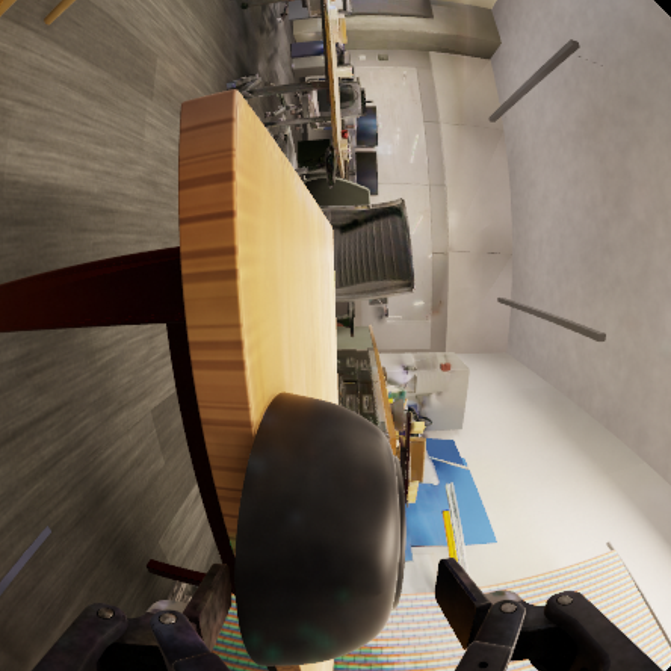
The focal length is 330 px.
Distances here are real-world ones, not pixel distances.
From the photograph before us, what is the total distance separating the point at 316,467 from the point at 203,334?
0.229 feet

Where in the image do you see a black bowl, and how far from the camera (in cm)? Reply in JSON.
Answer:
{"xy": [295, 561], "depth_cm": 9.9}

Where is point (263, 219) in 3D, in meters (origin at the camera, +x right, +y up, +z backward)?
(-0.035, 0.057, -0.152)

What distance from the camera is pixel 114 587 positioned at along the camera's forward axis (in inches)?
26.82

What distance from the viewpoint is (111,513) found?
778 millimetres

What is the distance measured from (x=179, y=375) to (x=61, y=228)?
84.3cm

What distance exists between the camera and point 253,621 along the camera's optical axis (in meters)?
0.089

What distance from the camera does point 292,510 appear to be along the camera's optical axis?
0.109 meters

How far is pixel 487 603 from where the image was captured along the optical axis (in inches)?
2.85

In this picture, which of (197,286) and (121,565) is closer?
(197,286)

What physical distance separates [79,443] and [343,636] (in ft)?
3.171

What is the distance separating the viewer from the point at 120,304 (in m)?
0.174

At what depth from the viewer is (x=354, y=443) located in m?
0.142

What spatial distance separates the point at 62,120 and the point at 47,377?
2.356 feet

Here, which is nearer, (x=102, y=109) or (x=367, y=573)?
(x=367, y=573)

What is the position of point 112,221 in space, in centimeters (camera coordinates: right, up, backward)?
(-72.6, 38.1, -86.4)

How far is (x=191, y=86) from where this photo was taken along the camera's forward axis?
1.237m
